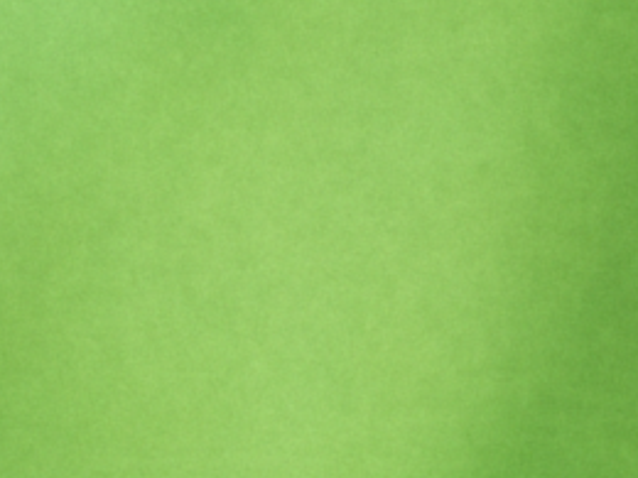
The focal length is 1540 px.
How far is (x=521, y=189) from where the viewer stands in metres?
0.159

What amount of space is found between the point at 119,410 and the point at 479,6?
0.057 m

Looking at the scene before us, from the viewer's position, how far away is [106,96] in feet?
0.512

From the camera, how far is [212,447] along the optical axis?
0.165 metres

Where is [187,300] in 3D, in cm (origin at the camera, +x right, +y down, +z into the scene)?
(-1.4, 0.6, 16.1)

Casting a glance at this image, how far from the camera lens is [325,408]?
0.164 meters

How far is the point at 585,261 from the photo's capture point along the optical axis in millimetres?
161

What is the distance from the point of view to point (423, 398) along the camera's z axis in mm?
164

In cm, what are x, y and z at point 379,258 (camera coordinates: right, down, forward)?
(0.6, 0.2, 16.1)

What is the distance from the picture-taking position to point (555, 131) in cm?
15.8

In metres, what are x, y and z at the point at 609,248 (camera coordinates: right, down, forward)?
(0.030, 0.001, 0.161)

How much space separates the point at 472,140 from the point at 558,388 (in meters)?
0.028

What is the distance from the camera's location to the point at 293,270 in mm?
161

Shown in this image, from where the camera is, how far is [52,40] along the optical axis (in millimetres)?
154

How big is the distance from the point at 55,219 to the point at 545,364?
54 millimetres
